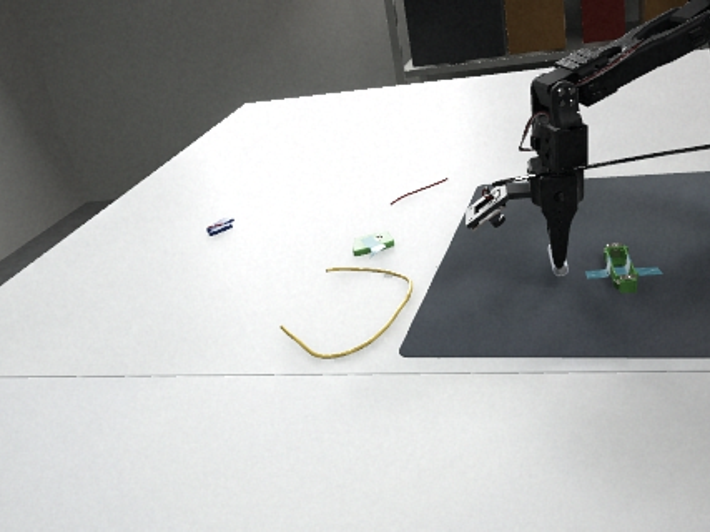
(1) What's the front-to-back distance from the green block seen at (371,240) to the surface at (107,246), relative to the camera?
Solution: 16.4 centimetres
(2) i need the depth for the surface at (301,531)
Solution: 50.3 centimetres
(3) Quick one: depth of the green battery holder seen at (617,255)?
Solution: 75.5 centimetres
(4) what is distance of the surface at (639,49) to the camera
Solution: 63.5 centimetres
